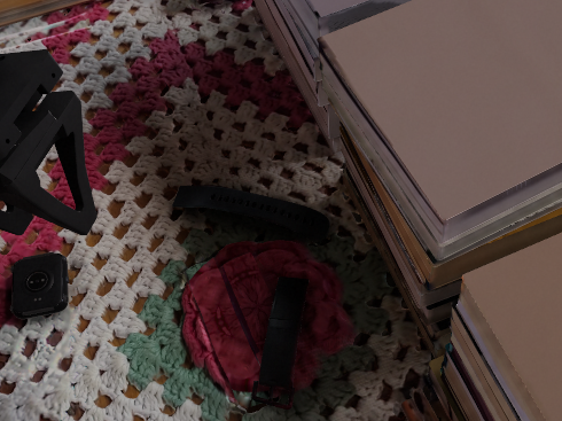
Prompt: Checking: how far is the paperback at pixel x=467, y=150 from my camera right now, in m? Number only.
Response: 0.438

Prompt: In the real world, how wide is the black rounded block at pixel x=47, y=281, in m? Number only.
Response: 0.036

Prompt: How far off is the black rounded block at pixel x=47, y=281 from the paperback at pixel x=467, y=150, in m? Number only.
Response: 0.313

